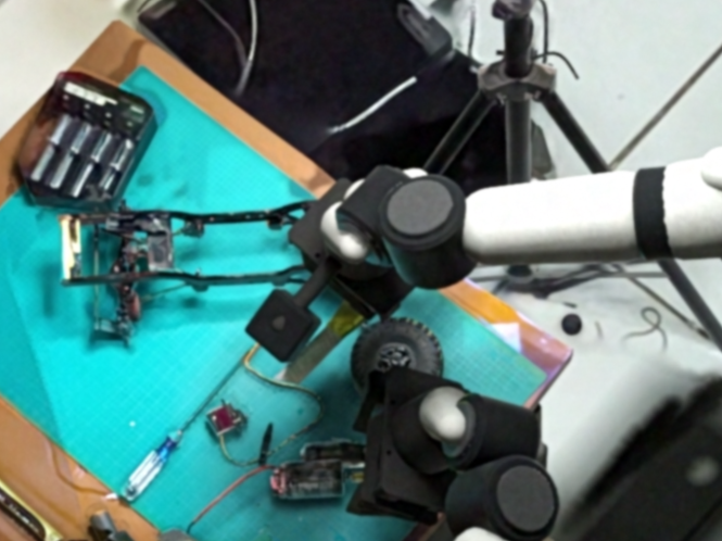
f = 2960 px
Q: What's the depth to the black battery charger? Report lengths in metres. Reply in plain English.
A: Close to 2.48 m.
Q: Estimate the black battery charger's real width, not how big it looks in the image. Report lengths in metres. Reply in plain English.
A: It's about 0.10 m across.
